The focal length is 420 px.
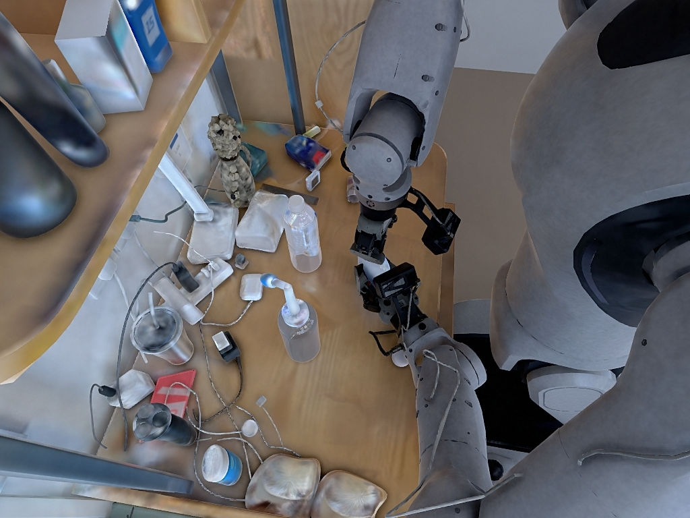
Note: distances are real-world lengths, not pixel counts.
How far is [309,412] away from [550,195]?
554 mm

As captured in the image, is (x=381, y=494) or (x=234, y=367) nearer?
(x=381, y=494)

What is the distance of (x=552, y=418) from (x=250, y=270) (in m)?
0.83

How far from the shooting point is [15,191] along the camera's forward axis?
296 millimetres

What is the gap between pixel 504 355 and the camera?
723 mm

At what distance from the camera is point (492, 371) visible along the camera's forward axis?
4.182ft

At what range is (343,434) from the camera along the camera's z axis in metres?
0.73

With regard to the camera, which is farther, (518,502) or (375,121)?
(375,121)

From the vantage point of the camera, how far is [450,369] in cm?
61.7

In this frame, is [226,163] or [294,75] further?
[294,75]

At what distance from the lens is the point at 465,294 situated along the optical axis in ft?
5.58

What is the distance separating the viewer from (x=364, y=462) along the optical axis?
2.328ft

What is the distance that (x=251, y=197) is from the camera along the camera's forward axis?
968 mm

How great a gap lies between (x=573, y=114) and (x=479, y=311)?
0.99 metres

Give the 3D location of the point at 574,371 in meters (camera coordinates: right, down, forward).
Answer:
(0.368, 0.180, 0.677)

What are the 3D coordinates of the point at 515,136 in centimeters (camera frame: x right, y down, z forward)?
(18.4, -13.2, 45.6)

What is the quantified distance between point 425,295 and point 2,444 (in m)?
0.70
